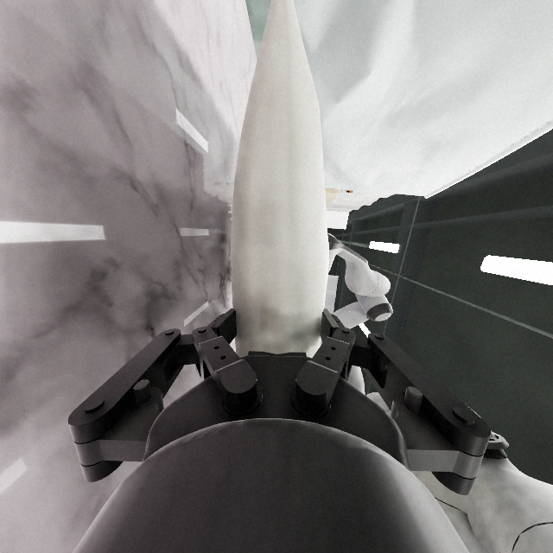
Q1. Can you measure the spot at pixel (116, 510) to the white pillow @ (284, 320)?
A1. About 93 mm

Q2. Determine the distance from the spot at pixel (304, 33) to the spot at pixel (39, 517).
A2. About 923 mm

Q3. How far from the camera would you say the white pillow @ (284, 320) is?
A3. About 114 mm

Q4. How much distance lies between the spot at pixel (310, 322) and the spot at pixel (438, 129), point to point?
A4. About 1139 mm

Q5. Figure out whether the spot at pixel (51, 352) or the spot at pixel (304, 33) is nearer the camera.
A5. The spot at pixel (51, 352)

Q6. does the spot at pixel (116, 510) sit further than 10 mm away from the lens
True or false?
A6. True

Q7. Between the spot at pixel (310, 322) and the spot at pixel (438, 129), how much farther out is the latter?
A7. About 612 mm

